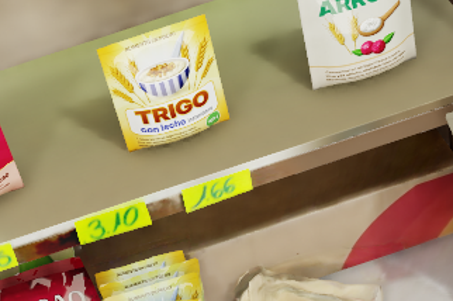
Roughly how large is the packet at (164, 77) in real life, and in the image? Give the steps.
Actual size ~ 11.4 cm
Edge pixels: (150, 31), (184, 137)
Size in the image = sqrt((184 - 150)**2 + (137 - 31)**2) = 111 px
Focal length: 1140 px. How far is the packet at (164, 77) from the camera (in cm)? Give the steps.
Depth = focal length * actual size / size in the image = 1140 * 11.4 / 111 = 117.1 cm
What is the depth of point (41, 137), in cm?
122.0
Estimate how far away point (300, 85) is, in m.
1.179
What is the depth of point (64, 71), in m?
1.303
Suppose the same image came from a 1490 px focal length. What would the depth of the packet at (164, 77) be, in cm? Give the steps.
Depth = focal length * actual size / size in the image = 1490 * 11.4 / 111 = 153.0 cm
